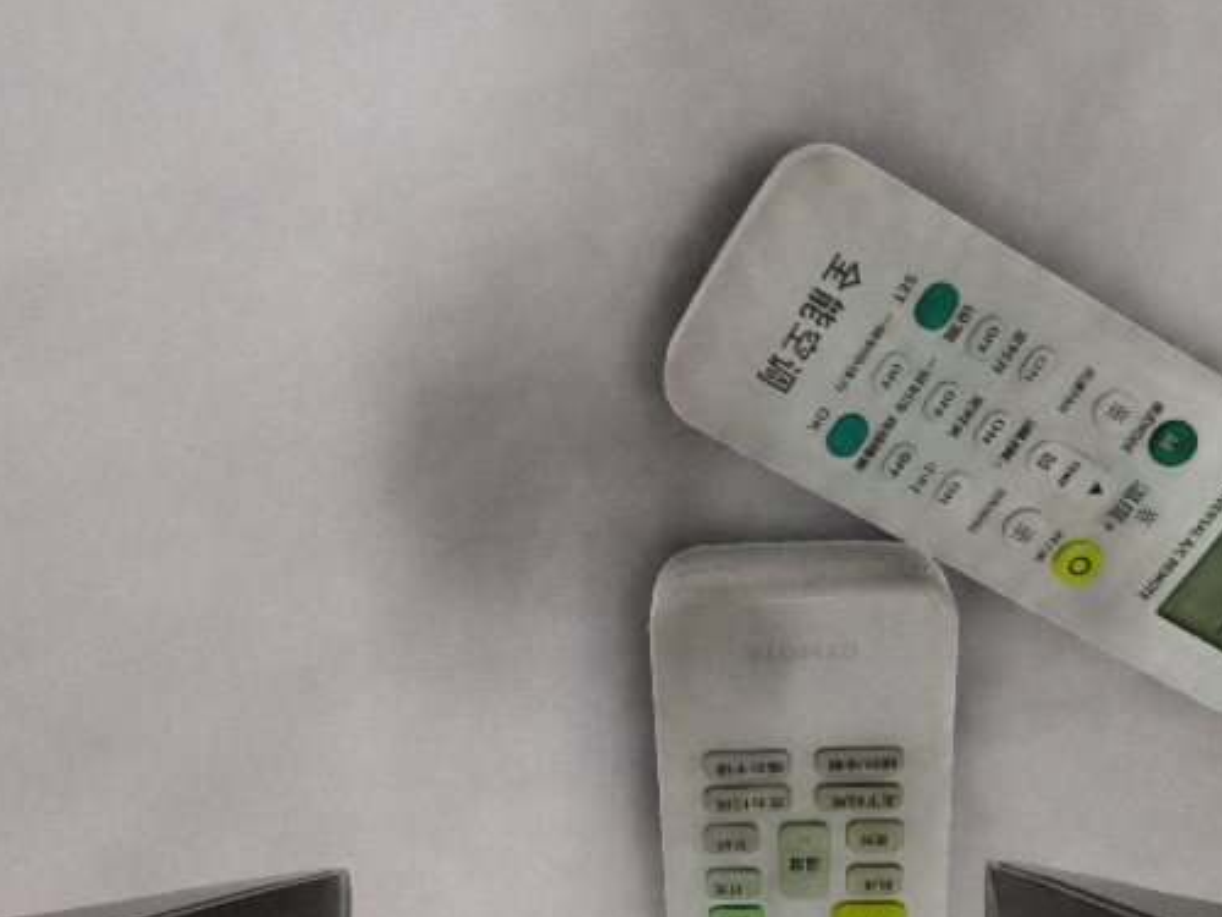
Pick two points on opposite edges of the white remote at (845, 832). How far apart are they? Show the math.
True span ≈ 5.3 cm
Edge pixels: (662, 832), (947, 832)
Span in the image = 947 - 662 = 285 px
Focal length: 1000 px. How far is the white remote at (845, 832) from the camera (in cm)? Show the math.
Distance = focal length * true span / span in the image = 1000 * 5.3 / 285 = 18.6 cm
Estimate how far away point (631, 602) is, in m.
0.19
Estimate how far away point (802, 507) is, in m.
0.19
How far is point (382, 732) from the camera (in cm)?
20.1
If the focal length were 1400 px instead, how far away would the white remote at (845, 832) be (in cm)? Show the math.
Distance = focal length * true span / span in the image = 1400 * 5.3 / 285 = 26.0 cm
